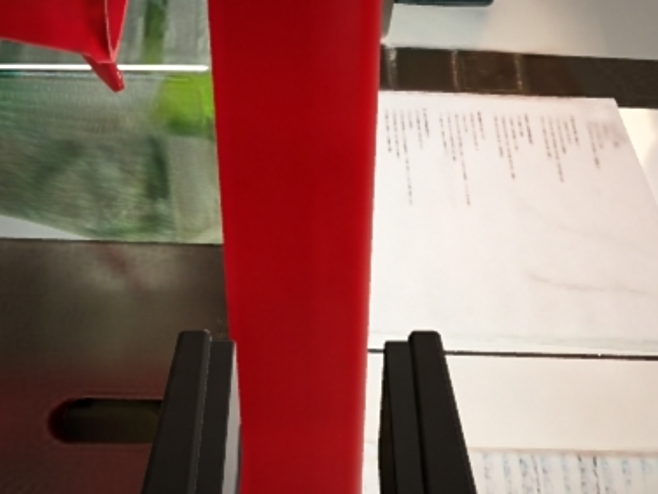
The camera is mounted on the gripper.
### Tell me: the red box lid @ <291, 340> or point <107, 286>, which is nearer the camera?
red box lid @ <291, 340>

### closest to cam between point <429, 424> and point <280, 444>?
point <429, 424>

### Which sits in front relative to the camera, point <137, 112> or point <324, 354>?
point <324, 354>

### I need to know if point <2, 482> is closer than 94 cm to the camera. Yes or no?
Yes.

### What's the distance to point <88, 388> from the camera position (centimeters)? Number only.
41.2

